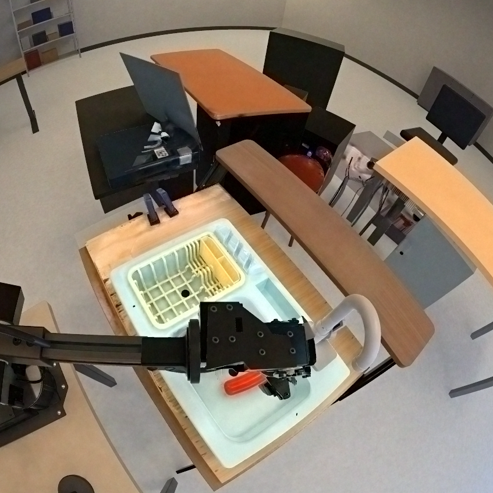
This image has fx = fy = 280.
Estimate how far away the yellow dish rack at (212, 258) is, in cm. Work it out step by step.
Actual size ≈ 18.1 cm
Edge pixels: (140, 303), (228, 253)
Size in pixels = √((228 − 140)² + (303 − 253)²) = 101 px
Depth = focal length × actual size / size in pixels = 280 × 18.1 / 101 = 50.2 cm
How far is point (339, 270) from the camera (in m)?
0.51
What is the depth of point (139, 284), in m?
0.52
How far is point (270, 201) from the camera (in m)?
0.58
